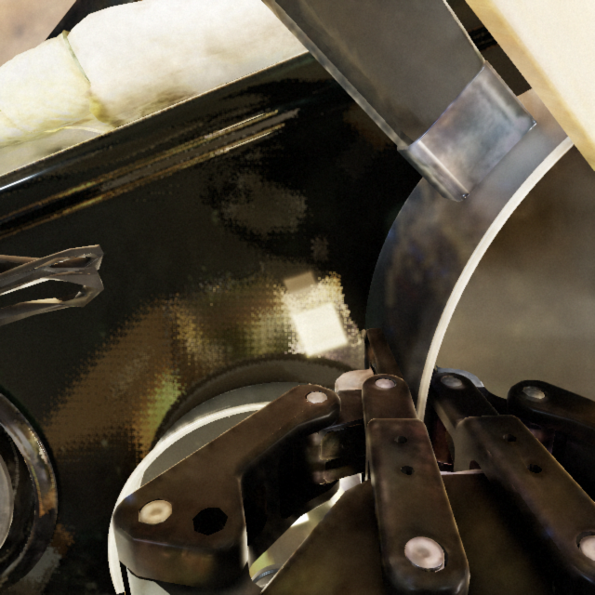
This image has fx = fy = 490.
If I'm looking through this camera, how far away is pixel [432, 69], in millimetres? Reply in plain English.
Seen from the camera, pixel [432, 69] lies at a depth of 116 millimeters.

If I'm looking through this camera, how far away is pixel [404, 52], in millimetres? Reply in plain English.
Seen from the camera, pixel [404, 52] lies at a depth of 112 millimeters.

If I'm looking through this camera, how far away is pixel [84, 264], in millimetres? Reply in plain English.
Seen from the camera, pixel [84, 264] lies at a depth of 109 millimeters.

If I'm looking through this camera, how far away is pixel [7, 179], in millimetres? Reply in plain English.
Seen from the camera, pixel [7, 179] lies at a depth of 259 millimeters.

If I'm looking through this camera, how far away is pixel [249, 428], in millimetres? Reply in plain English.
Seen from the camera, pixel [249, 428] lies at a depth of 108 millimeters.

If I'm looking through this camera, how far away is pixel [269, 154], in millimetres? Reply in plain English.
Seen from the camera, pixel [269, 154] lies at a depth of 262 millimeters.

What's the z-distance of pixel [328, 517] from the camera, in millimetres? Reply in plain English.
The camera is separated from pixel [328, 517] by 89 millimeters.

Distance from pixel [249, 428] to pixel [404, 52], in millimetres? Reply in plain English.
The direct distance between pixel [404, 52] and pixel [249, 428] works out to 92 millimeters.

